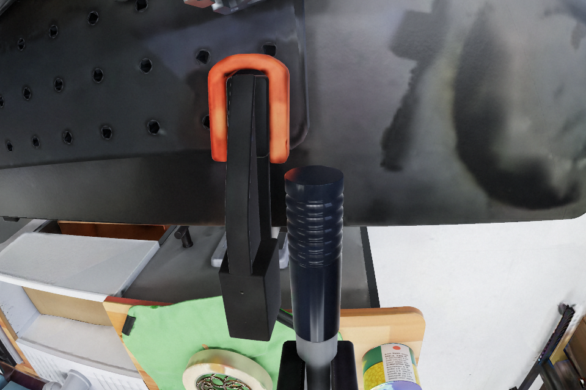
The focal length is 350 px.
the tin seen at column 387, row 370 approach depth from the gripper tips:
7 inches.
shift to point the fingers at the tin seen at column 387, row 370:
Right by 3 inches, then down by 8 inches.
